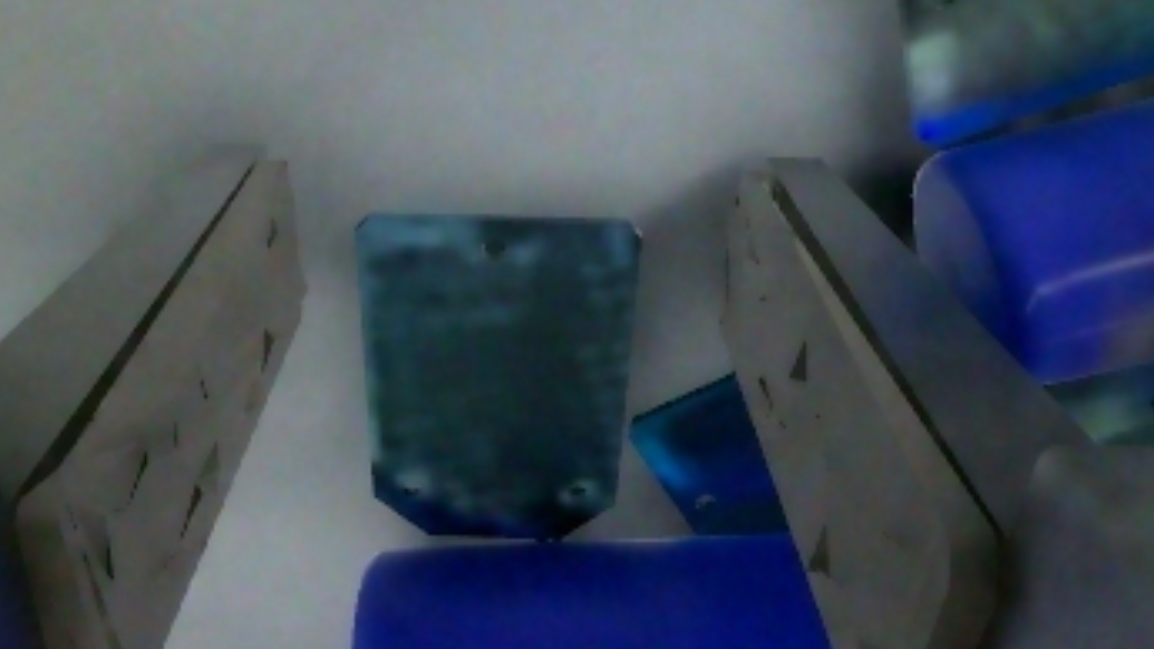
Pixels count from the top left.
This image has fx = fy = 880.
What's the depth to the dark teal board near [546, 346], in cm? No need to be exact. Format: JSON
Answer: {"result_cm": 8}
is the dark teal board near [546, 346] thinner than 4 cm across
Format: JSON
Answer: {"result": true}
